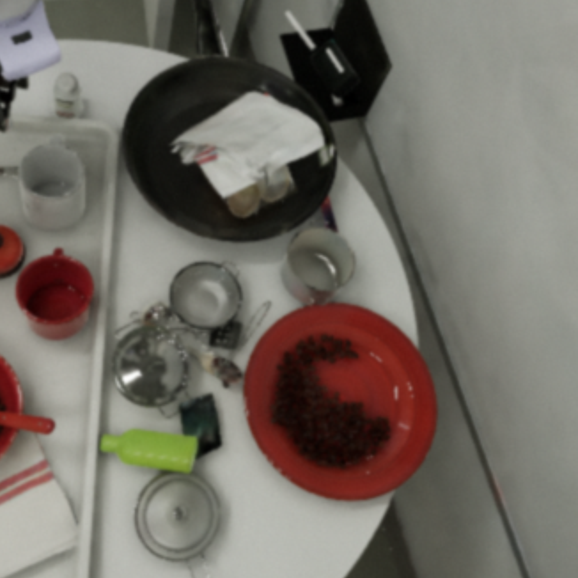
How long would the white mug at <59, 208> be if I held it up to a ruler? Around 12.9cm, longest side.
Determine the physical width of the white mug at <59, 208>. I'd put it at 8.0cm.
